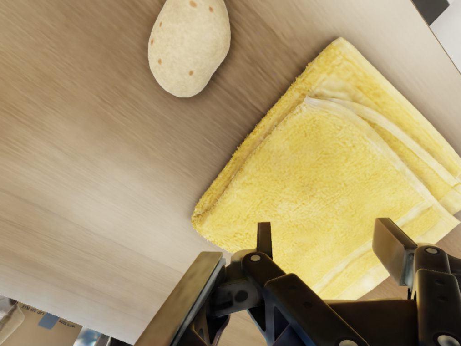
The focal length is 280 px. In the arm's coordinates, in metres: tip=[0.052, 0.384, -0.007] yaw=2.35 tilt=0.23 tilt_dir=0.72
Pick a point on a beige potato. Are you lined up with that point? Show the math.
Beige potato: at (193, 47)
Going straight down, the gripper lands at: (310, 189)
Offset right in the image ≈ -0.068 m
Offset up in the image ≈ 0.095 m
Image right, in the arm's axes = (cos(yaw), sin(yaw)) = (cos(2.35), sin(2.35)) = (-0.703, 0.711)
Image up, in the arm's axes = (-sin(yaw), cos(yaw)) = (-0.711, -0.703)
Move = offset right · image right + offset up · image up = -0.068 · (-0.703, 0.711) + 0.095 · (-0.711, -0.703) = (-0.020, -0.115) m
Target = tip + move = (0.052, 0.384) + (-0.020, -0.115) = (0.032, 0.269) m
Distance to move = √((-0.020)² + (-0.115)²) = 0.117 m
Lined up (within 0.02 m)? 0.117 ≥ 0.02, so no
